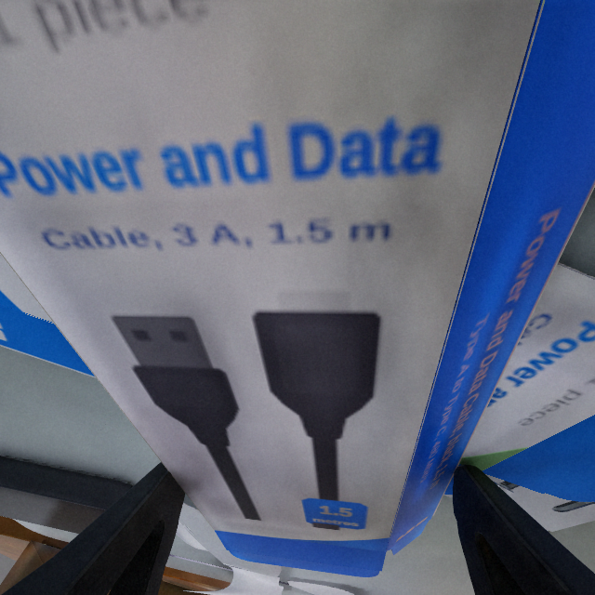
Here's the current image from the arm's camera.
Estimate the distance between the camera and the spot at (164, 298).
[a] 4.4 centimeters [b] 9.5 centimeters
[a]
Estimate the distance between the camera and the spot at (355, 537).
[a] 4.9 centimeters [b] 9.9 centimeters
[b]
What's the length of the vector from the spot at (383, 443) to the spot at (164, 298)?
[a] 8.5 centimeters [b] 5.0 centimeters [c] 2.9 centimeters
[b]
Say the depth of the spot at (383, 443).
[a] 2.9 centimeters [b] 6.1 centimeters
[b]
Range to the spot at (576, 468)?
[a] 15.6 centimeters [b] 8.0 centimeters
[b]
